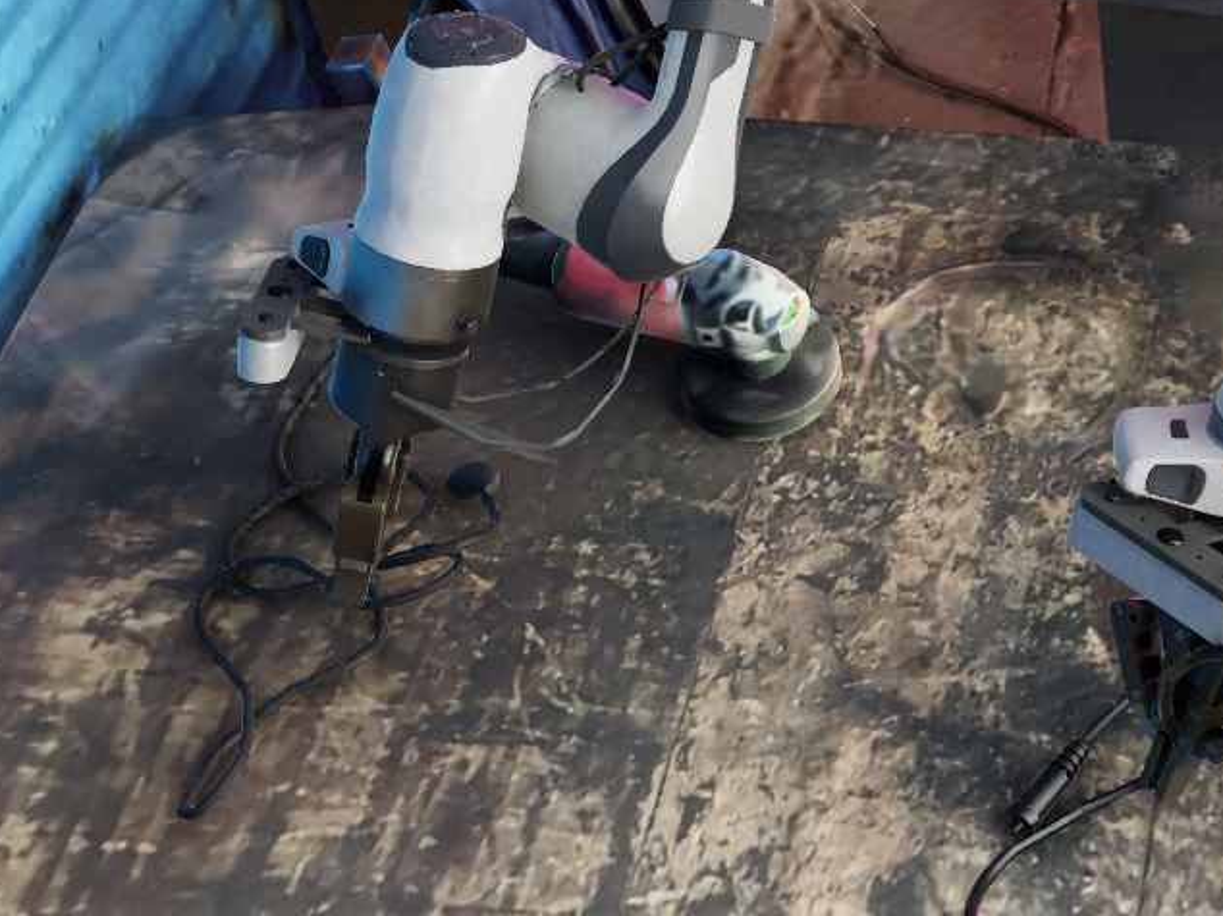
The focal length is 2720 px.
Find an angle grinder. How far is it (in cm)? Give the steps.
Location: (747, 361)
Edges: (679, 387), (809, 307)
Size in the image = sqrt((809 - 679)^2 + (387 - 307)^2) = 153 px
Real size ≈ 10.7 cm
Distance from the camera = focal length * real size / size in the image = 2720 * 10.7 / 153 = 190.2 cm
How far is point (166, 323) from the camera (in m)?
2.006
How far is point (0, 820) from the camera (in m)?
1.717
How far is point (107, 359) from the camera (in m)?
1.989
